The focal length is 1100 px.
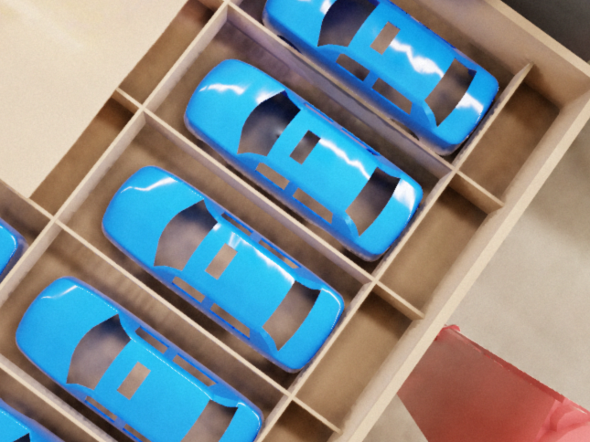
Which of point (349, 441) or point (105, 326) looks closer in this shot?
point (349, 441)

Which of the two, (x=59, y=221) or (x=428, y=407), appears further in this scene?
(x=428, y=407)

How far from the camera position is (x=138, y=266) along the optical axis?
56.1cm

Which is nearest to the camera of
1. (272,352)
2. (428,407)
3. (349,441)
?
(349,441)

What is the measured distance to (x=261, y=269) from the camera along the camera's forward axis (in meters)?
0.53

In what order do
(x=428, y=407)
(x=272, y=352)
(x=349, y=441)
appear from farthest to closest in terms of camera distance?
(x=428, y=407)
(x=272, y=352)
(x=349, y=441)

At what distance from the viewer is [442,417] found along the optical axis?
0.76 m

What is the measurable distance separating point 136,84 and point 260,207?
91 millimetres

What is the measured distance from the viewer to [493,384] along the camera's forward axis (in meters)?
0.71

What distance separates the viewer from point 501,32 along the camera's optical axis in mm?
552

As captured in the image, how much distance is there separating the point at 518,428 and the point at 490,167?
16.3 cm

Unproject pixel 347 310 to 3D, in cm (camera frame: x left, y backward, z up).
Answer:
(-2.6, -55.8, -4.5)

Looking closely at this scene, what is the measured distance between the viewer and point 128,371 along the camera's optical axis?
0.52 m

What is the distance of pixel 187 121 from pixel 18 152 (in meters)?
0.09

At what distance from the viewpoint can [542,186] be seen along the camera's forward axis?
1.08m

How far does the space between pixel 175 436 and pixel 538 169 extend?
0.703 ft

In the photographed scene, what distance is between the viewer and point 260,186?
1.854ft

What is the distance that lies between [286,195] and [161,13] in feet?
0.36

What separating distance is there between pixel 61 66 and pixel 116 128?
0.05 m

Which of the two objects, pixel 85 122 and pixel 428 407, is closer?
pixel 85 122

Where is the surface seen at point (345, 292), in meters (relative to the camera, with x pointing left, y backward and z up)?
(-0.026, -0.568, -0.037)

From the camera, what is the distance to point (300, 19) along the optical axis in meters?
0.56

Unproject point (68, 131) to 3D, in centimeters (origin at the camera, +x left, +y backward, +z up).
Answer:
(11.0, -53.3, 4.4)
